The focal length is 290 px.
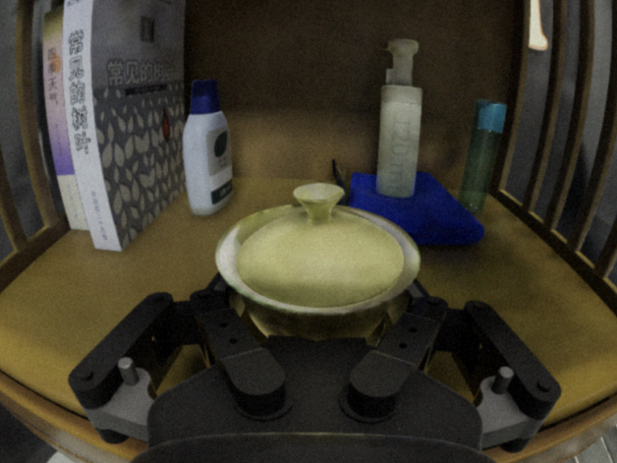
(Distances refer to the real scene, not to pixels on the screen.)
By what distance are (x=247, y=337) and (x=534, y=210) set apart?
1.054 meters

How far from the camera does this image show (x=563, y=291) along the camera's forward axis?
0.187 metres

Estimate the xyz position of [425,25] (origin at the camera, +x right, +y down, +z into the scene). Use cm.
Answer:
(14.9, -26.4, 29.1)

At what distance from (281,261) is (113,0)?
0.247 metres

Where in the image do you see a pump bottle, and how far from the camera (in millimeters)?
(395, 152), 302 millimeters

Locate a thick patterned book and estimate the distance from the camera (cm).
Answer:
[108,4], 14.3 cm

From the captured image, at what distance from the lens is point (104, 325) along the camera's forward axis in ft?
0.502

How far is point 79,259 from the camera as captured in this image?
212 mm

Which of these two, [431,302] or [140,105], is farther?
[140,105]

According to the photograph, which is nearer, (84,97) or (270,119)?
(84,97)

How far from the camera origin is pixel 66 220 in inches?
9.91

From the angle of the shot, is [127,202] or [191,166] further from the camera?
[191,166]

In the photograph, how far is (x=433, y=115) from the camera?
35.0cm

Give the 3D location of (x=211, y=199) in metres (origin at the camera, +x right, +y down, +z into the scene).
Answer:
(-0.098, -0.032, 0.285)

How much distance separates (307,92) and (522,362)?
36.0 centimetres

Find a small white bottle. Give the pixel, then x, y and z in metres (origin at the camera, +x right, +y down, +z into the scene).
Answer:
(205, 189), at (-0.101, -0.041, 0.277)

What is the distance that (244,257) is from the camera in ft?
0.400

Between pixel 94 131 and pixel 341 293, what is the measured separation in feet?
0.702

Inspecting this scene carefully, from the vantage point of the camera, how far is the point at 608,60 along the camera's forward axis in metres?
0.444

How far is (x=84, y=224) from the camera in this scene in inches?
9.96
